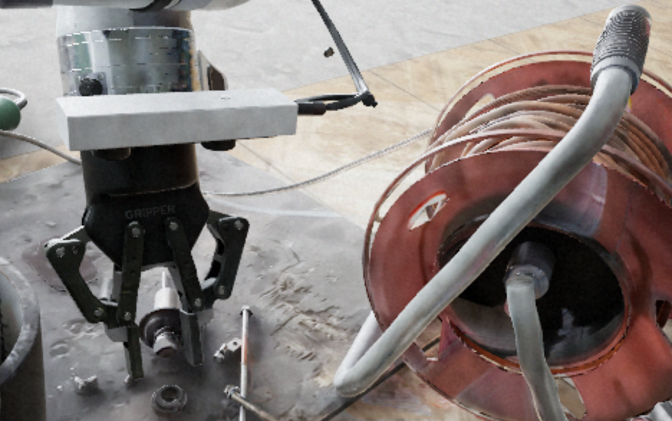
Along the viewing direction, how far away is the spot at (552,99)?
1. 55.7 centimeters
2. 37.5 centimeters
Answer: 1.
Tell me the distance from the camera to the spot at (142,109).
1. 28.9 centimeters
2. 42.1 centimeters
3. 19.8 centimeters
Answer: 2.
camera to the round dark bushing at pixel (161,392) distance pls
1. 53.7 centimeters
2. 113.9 centimeters
3. 241.5 centimeters
Answer: 1.
In this picture, how far from the camera is the red cable reel at pixel (593,290)?
1. 51.1 centimeters
2. 108.7 centimeters
Answer: 1.
